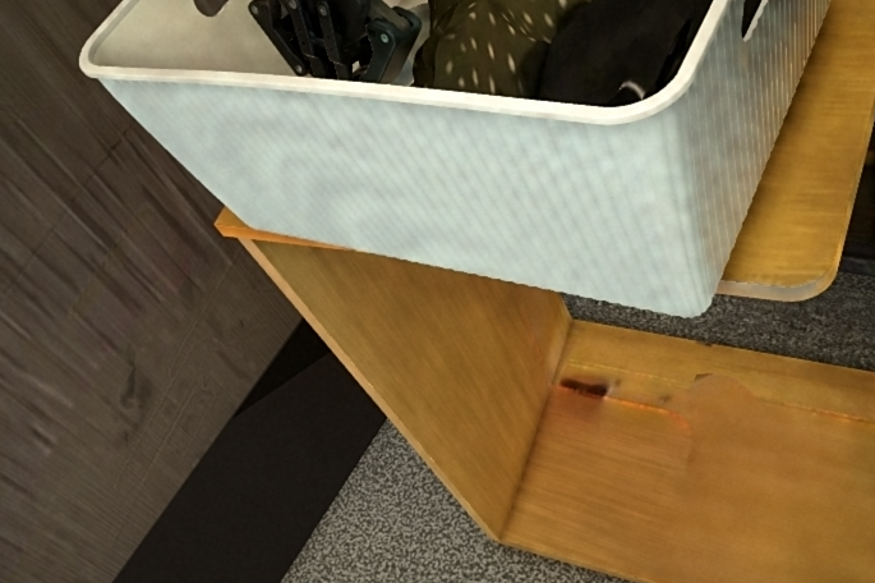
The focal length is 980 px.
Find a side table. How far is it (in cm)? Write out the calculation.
Position in the image: (585, 408)
Edge pixels: (519, 549), (577, 319)
Size in pixels = sqrt((577 - 519)^2 + (549 - 319)^2) = 237 px
True size ≈ 32.0 cm
Distance = focal length * true size / size in pixels = 980 * 32.0 / 237 = 132.3 cm
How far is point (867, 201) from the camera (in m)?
1.115
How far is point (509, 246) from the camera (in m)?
0.543
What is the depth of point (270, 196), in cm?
62.9
